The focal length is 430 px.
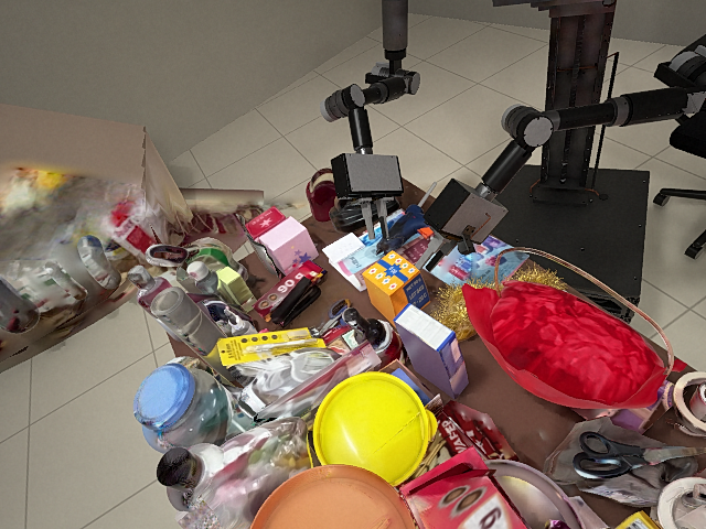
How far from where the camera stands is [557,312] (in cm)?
72.7

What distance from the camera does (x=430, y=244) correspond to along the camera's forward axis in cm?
79.1

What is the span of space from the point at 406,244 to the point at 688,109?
0.590m

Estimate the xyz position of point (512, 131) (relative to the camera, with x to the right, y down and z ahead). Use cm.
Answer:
(26.9, -22.5, 73.2)

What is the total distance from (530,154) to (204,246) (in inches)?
29.61

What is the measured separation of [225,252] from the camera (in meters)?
1.065

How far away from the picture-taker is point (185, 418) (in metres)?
0.688

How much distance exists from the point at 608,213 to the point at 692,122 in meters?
0.461

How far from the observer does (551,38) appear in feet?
3.676

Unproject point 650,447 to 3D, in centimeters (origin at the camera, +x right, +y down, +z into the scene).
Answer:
(42.1, 26.0, 61.4)

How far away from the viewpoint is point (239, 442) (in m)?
0.632

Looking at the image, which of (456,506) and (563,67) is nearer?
(456,506)

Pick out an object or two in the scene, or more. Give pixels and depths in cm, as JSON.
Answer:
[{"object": "yellow craft tool package", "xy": [264, 343], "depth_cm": 88.7}, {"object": "orange gift box", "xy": [383, 303], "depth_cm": 90.2}, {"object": "yellow plastic lid", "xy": [348, 418], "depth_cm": 68.2}, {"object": "big jar", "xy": [192, 420], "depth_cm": 69.0}, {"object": "grey cylinder", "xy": [178, 308], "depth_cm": 77.3}]

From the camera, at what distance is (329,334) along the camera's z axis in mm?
952

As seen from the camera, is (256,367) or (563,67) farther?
(563,67)

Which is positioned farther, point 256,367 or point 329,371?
point 256,367

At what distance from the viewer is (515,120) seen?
0.720m

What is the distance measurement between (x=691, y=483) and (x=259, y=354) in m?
0.699
